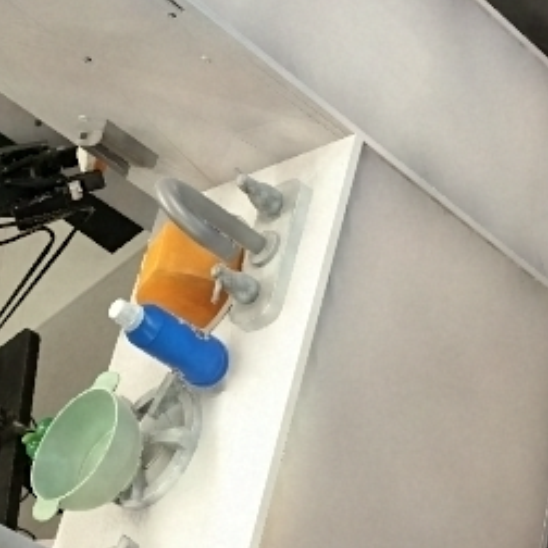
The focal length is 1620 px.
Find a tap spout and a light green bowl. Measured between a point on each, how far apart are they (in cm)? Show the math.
Tap spout: at (185, 203), depth ≈ 141.5 cm
Light green bowl: at (109, 455), depth ≈ 145.8 cm
Difference across the image ≈ 23.2 cm
Depth difference = 145.8 − 141.5 = 4.3 cm
Straight-line distance = √(difference across the image² + depth difference²) = √(23.2² + 4.3²) = 23.6 cm
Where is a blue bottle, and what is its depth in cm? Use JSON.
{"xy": [198, 364], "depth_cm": 149.1}
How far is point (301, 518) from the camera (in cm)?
143.3
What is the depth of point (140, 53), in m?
1.51
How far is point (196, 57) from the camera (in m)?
1.50
